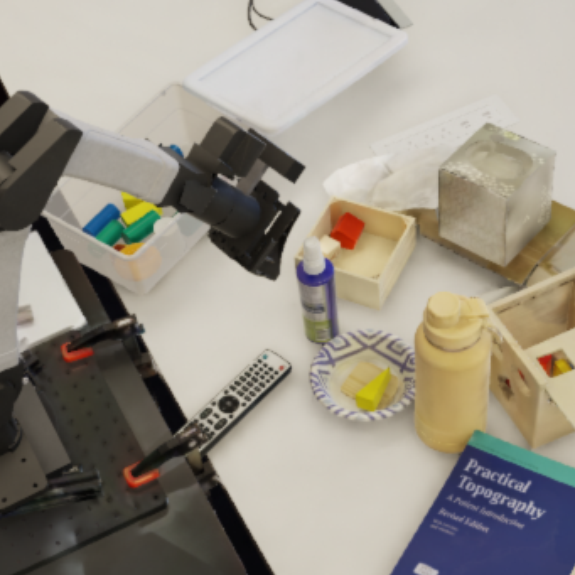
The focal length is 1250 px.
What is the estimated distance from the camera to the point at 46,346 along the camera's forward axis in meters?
1.630

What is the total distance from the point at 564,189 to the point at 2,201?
38.92 inches

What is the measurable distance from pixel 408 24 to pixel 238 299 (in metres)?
0.645

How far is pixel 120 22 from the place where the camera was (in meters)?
2.298

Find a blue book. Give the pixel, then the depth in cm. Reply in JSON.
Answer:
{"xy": [483, 569], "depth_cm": 150.2}

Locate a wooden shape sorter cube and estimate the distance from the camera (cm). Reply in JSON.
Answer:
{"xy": [574, 402], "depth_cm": 154.0}

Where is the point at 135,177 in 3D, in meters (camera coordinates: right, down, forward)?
(-0.168, -0.121, 1.386)

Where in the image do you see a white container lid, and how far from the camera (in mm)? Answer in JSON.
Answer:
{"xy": [247, 73], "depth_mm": 2010}

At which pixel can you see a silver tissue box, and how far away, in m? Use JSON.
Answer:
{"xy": [494, 223], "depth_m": 1.731}

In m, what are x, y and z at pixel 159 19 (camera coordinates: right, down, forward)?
(-0.234, -0.486, 2.292)

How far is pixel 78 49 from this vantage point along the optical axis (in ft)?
7.421

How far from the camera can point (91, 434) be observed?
1534 mm

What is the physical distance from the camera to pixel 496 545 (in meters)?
1.520

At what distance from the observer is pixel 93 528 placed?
57.00 inches

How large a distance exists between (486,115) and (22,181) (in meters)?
1.010

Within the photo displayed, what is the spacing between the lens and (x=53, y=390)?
158.3 centimetres

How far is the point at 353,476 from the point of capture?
165.0 centimetres
